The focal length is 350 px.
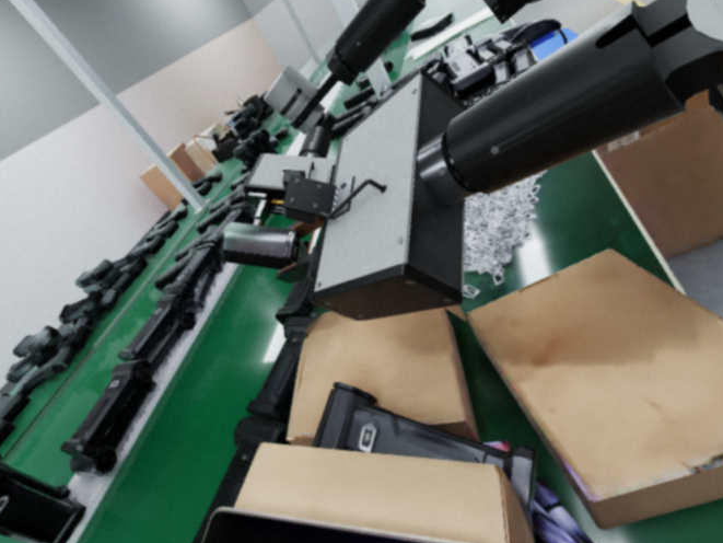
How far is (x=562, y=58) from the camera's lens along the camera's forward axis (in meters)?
0.144

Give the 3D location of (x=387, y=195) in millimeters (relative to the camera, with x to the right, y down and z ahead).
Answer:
(12, -43, 201)

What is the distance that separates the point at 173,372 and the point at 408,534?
0.589 m

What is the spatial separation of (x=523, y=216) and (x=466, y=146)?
1.137 feet

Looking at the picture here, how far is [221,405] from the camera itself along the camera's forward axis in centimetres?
51.9

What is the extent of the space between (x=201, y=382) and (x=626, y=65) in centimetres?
63.2

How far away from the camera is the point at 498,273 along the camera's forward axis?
17.13 inches

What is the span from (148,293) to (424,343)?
37.65 inches

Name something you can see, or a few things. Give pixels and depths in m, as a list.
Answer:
- shut cardboard box (631, 394): 0.262 m

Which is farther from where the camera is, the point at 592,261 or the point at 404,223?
the point at 592,261

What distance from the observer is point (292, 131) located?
1.576 metres

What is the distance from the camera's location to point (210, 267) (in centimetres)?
79.7

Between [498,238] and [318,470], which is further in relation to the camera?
[498,238]

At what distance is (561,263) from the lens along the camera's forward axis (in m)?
0.423

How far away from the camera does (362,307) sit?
0.723 ft

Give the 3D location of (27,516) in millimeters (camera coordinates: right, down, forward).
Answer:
(-433, 316, 407)

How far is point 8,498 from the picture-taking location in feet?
1.283

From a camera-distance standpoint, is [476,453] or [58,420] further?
[58,420]
